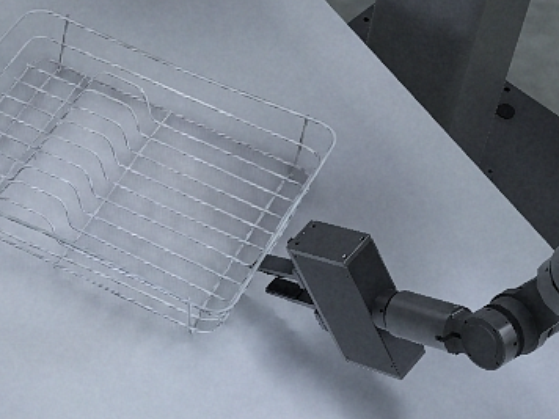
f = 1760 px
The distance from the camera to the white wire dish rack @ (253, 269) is 6.1 feet.
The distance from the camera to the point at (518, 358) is 6.4 feet.
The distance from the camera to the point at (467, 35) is 7.1 feet.
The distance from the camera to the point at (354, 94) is 7.1 feet.
